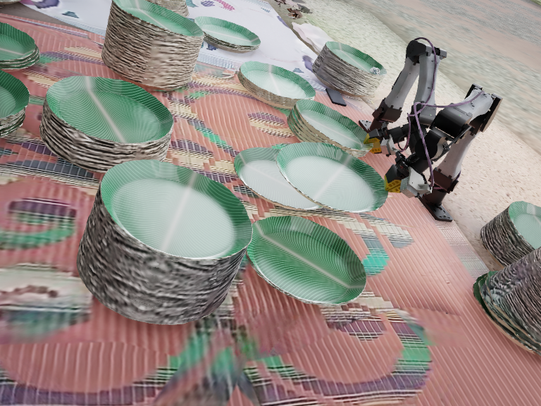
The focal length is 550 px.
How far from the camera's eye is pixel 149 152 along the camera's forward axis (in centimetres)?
142.1

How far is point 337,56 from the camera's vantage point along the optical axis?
2.484 metres

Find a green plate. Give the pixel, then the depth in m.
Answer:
(323, 167), 1.567 m

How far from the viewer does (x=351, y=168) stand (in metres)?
1.610

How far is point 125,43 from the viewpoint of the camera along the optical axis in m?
1.787

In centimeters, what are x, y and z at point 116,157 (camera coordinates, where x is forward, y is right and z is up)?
(137.2, -38.3, 11.3)

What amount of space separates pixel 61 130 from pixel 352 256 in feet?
2.617

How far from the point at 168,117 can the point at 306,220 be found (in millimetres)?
483

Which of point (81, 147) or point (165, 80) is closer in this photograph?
point (81, 147)

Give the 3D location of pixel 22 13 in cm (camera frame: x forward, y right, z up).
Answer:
(208.3, -93.6, 71.5)

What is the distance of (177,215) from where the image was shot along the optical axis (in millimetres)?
1139

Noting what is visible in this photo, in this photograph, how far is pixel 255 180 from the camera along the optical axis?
1.631 metres

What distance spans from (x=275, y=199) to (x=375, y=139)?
61.9 cm

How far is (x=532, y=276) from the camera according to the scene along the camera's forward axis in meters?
1.385

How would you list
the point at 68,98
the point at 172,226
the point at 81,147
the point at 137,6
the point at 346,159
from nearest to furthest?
the point at 172,226
the point at 81,147
the point at 68,98
the point at 346,159
the point at 137,6

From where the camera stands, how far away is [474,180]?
86.90 inches

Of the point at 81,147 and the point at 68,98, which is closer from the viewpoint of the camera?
the point at 81,147

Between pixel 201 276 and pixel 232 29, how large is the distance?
6.300 ft
